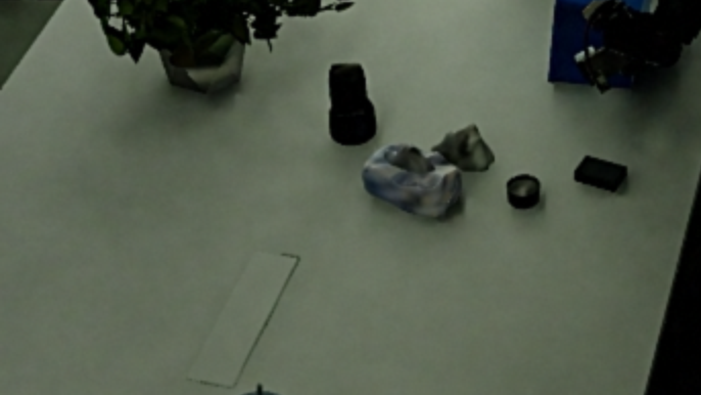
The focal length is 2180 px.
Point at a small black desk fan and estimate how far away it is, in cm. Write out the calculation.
Position in the image: (344, 97)
Edge pixels: (352, 61), (352, 144)
Size in the image = 144 − 61 = 83 px
Physical size ≈ 14.5 cm
Depth = focal length × physical size ÷ size in the image = 2180 × 14.5 ÷ 83 = 380.8 cm
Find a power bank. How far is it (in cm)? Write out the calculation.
Position in the image: (599, 172)
Edge pixels: (576, 166), (623, 180)
Size in the image = √((623 − 576)² + (180 − 166)²) = 49 px
Physical size ≈ 8.2 cm
Depth = focal length × physical size ÷ size in the image = 2180 × 8.2 ÷ 49 = 364.8 cm
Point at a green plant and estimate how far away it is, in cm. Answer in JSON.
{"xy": [209, 31], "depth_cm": 372.7}
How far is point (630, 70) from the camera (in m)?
3.658
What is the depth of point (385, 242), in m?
3.480
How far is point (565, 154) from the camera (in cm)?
365.4
